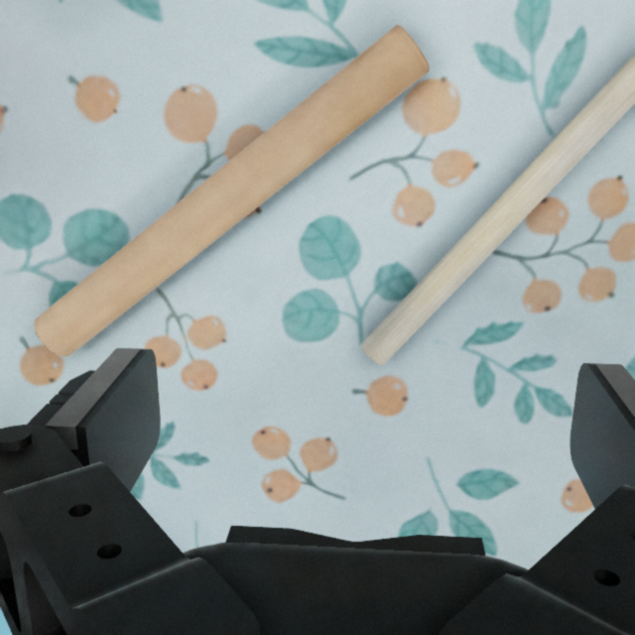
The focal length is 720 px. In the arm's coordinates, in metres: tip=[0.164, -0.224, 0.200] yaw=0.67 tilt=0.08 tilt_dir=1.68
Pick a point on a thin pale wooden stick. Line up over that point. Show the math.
Thin pale wooden stick: pixel (440, 292)
Going straight down, the gripper lands at: (351, 225)
Error right in the picture ≈ 0.047 m
Error up in the picture ≈ -0.032 m
Picture right, in the arm's axes = (cos(yaw), sin(yaw)) = (cos(0.67), sin(0.67)) = (0.784, 0.621)
Picture up, in the arm's axes = (-sin(yaw), cos(yaw)) = (-0.621, 0.784)
Move = error right · picture right + error up · picture up = 0.047 · (0.784, 0.621) + (-0.032) · (-0.621, 0.784) = (0.057, 0.004) m
Target = tip + move = (0.164, -0.224) + (0.057, 0.004) = (0.221, -0.220) m
Distance to move = √(0.057² + 0.004²) = 0.057 m
Lined up before the move (within 0.02 m)? 0.057 ≥ 0.02, so no
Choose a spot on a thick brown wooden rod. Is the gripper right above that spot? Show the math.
Thick brown wooden rod: pixel (262, 176)
Going straight down, the gripper lands at: (351, 225)
Error right in the picture ≈ -0.044 m
Error up in the picture ≈ 0.028 m
Picture right, in the arm's axes = (cos(yaw), sin(yaw)) = (cos(0.67), sin(0.67)) = (0.784, 0.621)
Picture up, in the arm's axes = (-sin(yaw), cos(yaw)) = (-0.621, 0.784)
Move = error right · picture right + error up · picture up = -0.044 · (0.784, 0.621) + 0.028 · (-0.621, 0.784) = (-0.052, -0.005) m
Target = tip + move = (0.164, -0.224) + (-0.052, -0.005) = (0.112, -0.229) m
Distance to move = √((-0.052)² + (-0.005)²) = 0.052 m
Lined up (within 0.02 m)? 0.052 ≥ 0.02, so no
